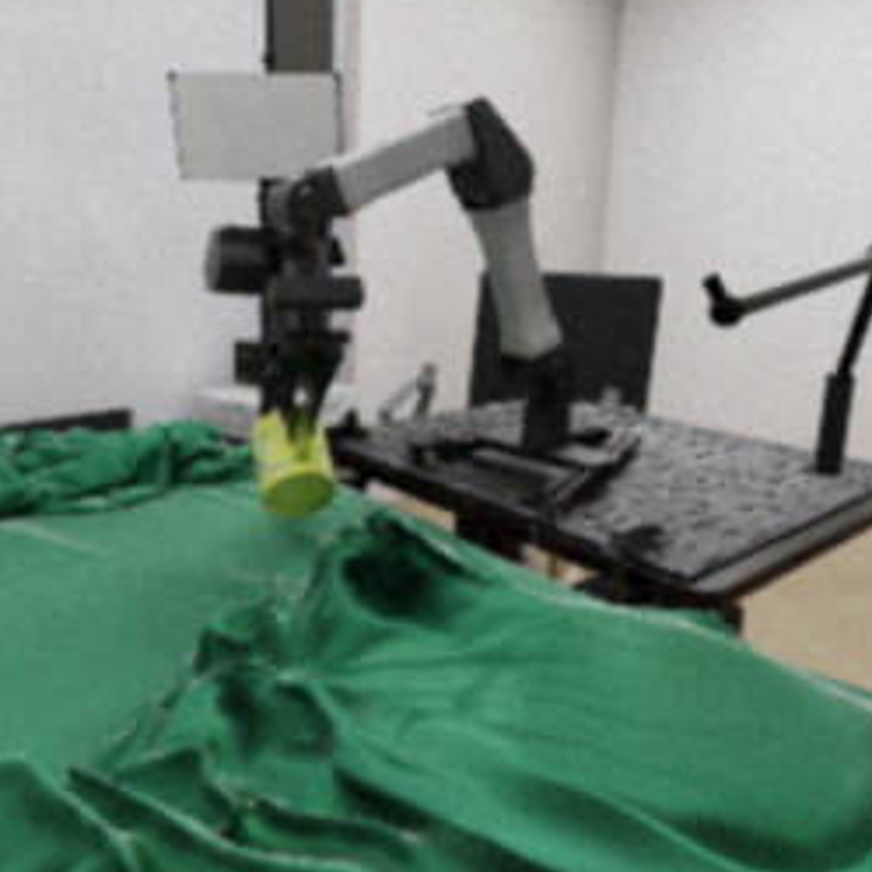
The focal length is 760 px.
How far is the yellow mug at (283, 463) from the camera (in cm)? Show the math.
True size ≈ 8.4 cm
Endpoints: (255, 471), (328, 453)
Size in pixels = √((328 - 255)² + (471 - 453)²) = 75 px
Depth = focal length × true size / size in pixels = 760 × 8.4 / 75 = 85.1 cm
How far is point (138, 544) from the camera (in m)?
0.84
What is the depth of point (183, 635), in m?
0.65
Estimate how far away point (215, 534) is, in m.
0.88
